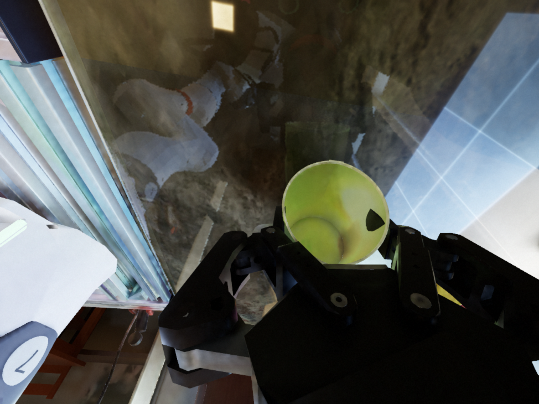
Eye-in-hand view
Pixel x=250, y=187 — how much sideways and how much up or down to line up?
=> 64 mm to the left; 10 mm up
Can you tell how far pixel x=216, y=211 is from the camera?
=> 224 mm
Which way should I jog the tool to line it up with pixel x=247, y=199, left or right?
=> Left
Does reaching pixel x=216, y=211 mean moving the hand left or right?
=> Left
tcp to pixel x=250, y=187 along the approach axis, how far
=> 36 mm
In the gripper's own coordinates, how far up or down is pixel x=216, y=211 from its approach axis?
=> 22 mm down
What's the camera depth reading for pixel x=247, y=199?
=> 211 mm
